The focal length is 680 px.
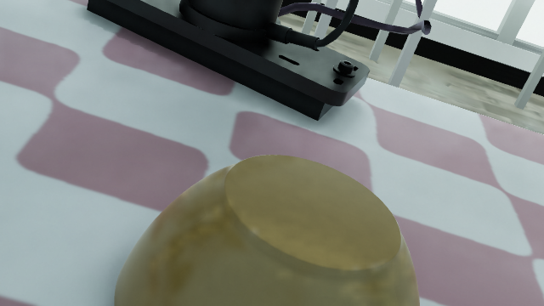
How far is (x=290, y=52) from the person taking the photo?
45.4 cm

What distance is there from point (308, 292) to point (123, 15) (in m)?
0.309

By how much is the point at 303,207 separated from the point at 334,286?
3.4cm

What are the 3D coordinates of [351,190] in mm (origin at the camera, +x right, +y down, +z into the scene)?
(30, 14, 258)

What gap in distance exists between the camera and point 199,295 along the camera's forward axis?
215 millimetres

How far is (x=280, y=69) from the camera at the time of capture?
42.9 centimetres

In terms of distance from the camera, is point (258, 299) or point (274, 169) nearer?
point (258, 299)

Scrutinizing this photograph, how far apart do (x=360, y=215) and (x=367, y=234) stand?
11 millimetres

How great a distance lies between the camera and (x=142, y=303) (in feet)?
0.749

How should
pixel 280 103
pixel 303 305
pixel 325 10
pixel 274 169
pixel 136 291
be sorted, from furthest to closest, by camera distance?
pixel 325 10 → pixel 280 103 → pixel 274 169 → pixel 136 291 → pixel 303 305

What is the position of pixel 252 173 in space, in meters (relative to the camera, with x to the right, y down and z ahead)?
(-0.007, 0.007, 0.246)

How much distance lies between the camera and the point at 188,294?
0.217 metres

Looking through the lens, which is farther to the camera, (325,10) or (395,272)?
(325,10)

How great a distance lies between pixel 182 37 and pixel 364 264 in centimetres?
27.3

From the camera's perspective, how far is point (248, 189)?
0.237 meters

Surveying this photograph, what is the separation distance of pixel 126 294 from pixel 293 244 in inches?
2.55

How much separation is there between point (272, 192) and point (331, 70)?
22.4 centimetres

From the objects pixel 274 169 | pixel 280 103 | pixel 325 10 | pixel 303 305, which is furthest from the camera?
pixel 325 10

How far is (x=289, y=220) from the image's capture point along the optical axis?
0.228 metres

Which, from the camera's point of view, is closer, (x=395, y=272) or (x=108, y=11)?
(x=395, y=272)

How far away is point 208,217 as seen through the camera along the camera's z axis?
0.745ft

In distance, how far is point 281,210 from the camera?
23.2 cm

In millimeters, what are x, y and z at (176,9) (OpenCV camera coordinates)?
(-64, -95, 456)
